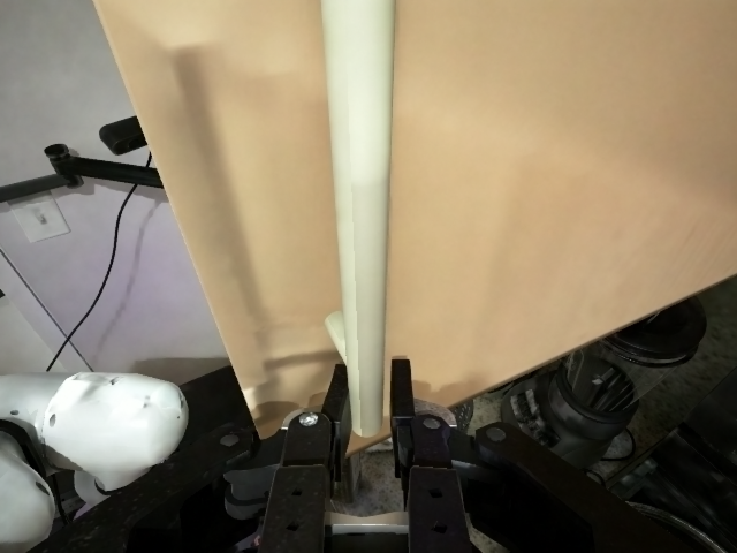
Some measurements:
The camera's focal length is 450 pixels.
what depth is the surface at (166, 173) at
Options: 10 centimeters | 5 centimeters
10 centimeters
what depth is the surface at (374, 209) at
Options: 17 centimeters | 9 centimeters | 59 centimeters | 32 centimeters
9 centimeters
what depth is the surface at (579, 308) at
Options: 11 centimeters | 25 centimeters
25 centimeters
